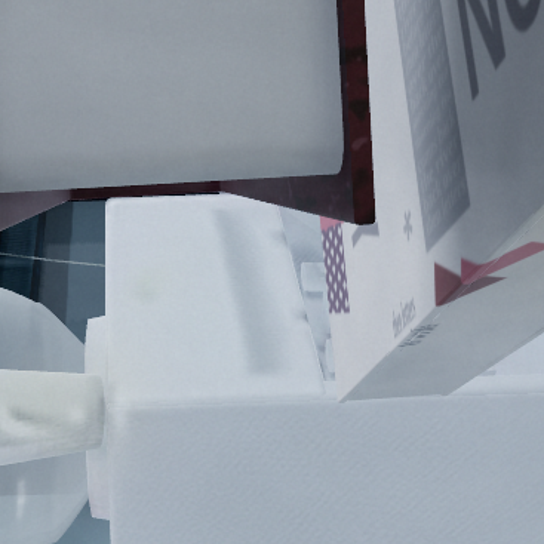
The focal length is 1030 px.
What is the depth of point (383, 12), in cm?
28.9
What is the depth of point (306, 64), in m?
0.10
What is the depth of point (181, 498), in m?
0.80
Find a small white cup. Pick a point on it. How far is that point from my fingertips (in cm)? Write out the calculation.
Where the fingertips would meet: at (31, 260), depth ≈ 8.2 cm
Small white cup: at (8, 409), depth ≈ 75.3 cm
Forward = object depth - fingertip depth = 75.3 - 8.2 = 67.1 cm
Right of the fingertips ≈ -8.5 cm
Down from the fingertips ≈ 15.6 cm
Distance = sqrt(forward^2 + right^2 + down^2) = sqrt(67.1^2 + (-8.5)^2 + 15.6^2) = 69.4 cm
